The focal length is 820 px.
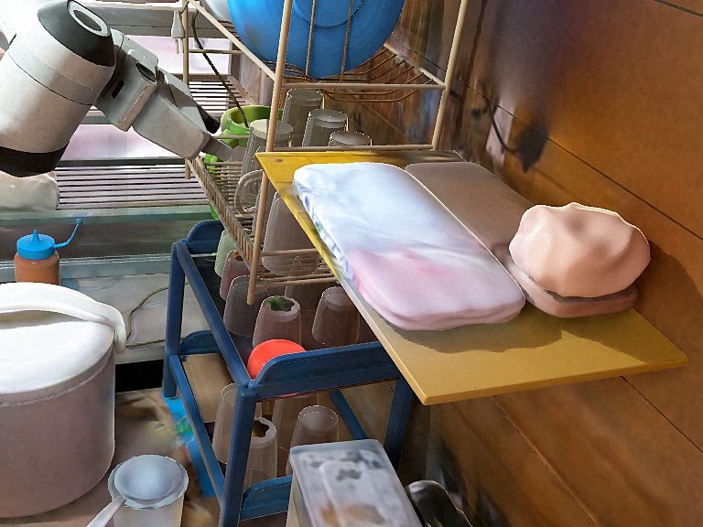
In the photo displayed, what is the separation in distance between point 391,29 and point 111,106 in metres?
0.338

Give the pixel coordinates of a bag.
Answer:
[615,252]

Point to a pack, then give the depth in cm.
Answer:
(422, 238), 71.2 cm

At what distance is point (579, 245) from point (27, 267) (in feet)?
3.346

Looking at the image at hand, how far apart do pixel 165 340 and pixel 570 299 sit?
842 millimetres

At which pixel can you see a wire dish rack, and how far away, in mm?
(458, 36), 911 mm

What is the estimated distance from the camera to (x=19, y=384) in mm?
1007

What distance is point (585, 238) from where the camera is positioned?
2.069 feet

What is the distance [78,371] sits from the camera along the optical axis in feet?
3.444

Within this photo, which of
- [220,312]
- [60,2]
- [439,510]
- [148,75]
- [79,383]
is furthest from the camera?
[220,312]

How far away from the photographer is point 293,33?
0.927 metres

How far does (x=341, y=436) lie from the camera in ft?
4.098

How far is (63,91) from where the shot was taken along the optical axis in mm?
810

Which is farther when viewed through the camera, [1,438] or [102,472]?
[102,472]

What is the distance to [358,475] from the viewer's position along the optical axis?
97.7 centimetres

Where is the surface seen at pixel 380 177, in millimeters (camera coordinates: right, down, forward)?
(29, -86, 823)

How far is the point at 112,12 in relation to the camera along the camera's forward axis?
133.0cm

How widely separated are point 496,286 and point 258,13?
44.7 cm

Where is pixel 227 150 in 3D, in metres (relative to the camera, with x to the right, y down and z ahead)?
(-0.147, -0.134, 0.977)

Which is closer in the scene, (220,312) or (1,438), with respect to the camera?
(1,438)
